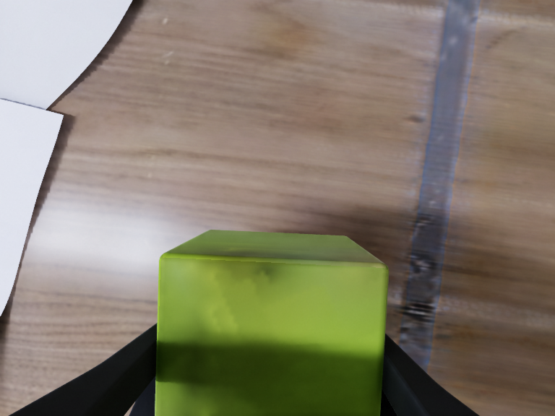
Prompt: How far off is the spot at pixel (418, 203) from whoever took this picture? (in m) Number only.
Response: 0.20

Prompt: Give an estimate of the distance between the spot at pixel (453, 301) and the spot at pixel (277, 255). (in m) Number only.
Response: 0.16

Prompt: I need the depth offset of the spot at pixel (418, 219) relative to the spot at pixel (298, 299), please. (in m) Number only.
Response: 0.12

Prompt: How far away does the spot at pixel (453, 301) sit from the point where this was shot? (in m) Number only.
Response: 0.20

Prompt: depth from camera for the spot at pixel (460, 6)
(in m) Number only.
Response: 0.20

